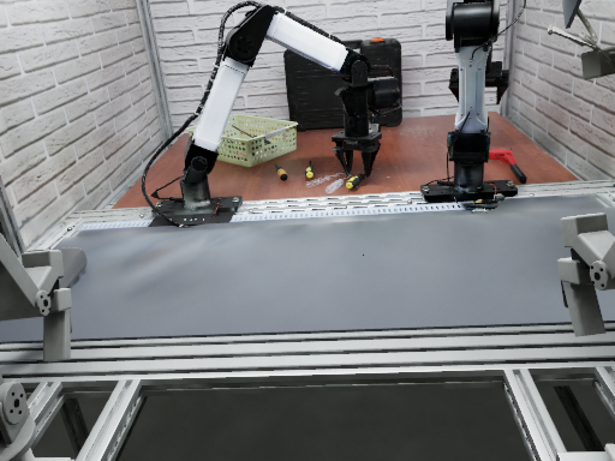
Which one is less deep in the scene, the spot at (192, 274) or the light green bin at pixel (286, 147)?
Pretty sure it's the spot at (192, 274).

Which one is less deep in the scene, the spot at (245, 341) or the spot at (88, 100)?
Pretty sure it's the spot at (245, 341).

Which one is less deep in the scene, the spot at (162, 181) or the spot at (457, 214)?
Pretty sure it's the spot at (457, 214).

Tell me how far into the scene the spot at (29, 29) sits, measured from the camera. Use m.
It's about 1.144 metres away.

